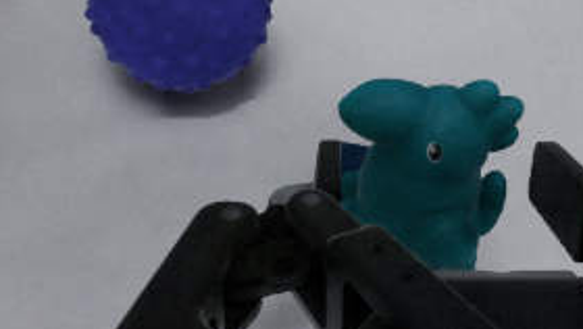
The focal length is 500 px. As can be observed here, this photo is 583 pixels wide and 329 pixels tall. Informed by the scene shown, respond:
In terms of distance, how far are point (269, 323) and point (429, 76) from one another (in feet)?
0.580

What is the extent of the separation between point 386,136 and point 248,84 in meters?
0.144

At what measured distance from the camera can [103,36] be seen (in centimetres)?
22.5

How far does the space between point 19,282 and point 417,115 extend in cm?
17.1

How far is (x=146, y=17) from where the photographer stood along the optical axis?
0.208 metres

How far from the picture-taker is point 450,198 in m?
0.155

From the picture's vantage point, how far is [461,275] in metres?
0.097

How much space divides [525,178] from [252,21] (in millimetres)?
179

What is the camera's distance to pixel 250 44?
0.235 m

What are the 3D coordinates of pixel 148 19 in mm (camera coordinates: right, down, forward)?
(-57, -61, 208)

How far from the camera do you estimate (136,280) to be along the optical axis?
0.222 meters

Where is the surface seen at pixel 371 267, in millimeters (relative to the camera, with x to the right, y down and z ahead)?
(15, 18, 89)

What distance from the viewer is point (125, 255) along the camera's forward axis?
0.226m

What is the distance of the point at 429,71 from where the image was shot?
1.000 ft

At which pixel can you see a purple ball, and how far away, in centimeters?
[163, 13], 20.7 centimeters
